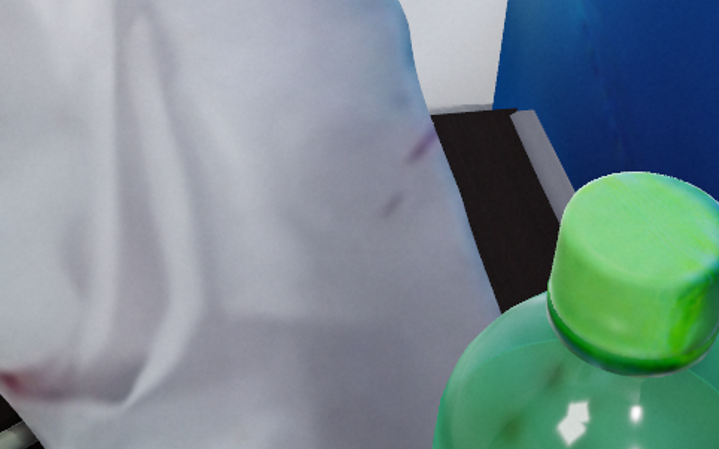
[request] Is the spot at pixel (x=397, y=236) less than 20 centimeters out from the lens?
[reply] no
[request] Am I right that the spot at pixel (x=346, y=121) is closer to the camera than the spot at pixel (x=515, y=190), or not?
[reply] yes
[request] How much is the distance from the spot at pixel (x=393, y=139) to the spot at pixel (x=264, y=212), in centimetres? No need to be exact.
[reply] ~4 centimeters
